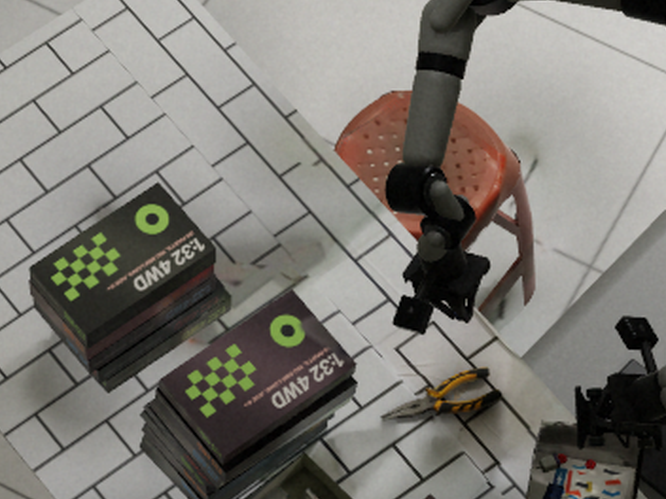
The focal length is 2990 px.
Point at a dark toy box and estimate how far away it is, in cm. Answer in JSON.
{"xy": [150, 237], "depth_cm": 390.0}
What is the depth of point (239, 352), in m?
3.754
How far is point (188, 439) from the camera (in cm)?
378.8
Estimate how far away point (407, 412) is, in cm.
401.3
